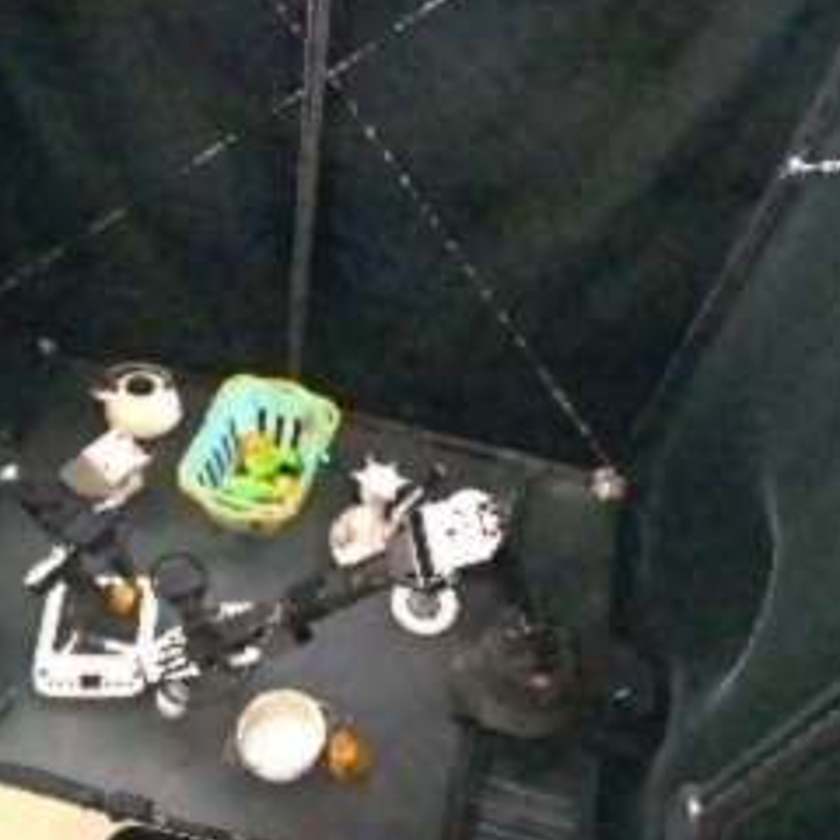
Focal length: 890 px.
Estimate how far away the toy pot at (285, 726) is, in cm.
117.7
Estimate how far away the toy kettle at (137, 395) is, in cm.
146.6
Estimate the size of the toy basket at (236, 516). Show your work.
Real size ≈ 26.5 cm
Opposite edges: (220, 524), (292, 381)
Size in pixels = √((292 − 220)² + (524 − 381)²) = 160 px
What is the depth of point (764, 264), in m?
1.132
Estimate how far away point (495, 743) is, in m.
1.294
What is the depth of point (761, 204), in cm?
112.4
